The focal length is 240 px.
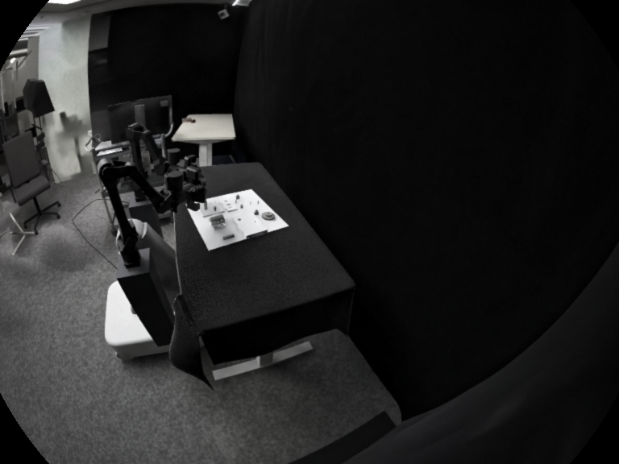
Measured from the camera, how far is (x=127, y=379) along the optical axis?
3.115ft

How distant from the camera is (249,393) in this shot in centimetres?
111.8

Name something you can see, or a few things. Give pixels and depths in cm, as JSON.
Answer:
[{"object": "desk", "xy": [207, 130], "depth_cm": 210.1}, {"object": "white task board", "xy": [250, 223], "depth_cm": 104.3}]

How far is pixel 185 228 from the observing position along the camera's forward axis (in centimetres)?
96.6

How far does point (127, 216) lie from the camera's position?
194.3cm

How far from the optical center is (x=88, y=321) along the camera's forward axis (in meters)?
1.114

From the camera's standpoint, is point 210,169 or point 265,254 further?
point 210,169

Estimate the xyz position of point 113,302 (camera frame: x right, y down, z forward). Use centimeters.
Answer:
(-122.4, 44.0, 110.3)

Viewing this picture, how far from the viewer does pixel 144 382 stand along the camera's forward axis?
3.211 feet

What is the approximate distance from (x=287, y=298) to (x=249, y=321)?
152mm

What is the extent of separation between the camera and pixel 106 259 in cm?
157.9

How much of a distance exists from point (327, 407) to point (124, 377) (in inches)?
48.52

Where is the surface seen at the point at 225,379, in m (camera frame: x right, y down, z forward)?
(-0.488, 0.856, 1.152)

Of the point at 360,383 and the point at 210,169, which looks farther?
the point at 210,169

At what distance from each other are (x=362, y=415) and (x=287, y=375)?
20.26 inches

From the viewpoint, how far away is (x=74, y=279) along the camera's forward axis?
1318 millimetres

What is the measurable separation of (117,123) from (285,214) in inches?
65.37

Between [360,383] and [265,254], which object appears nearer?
[265,254]
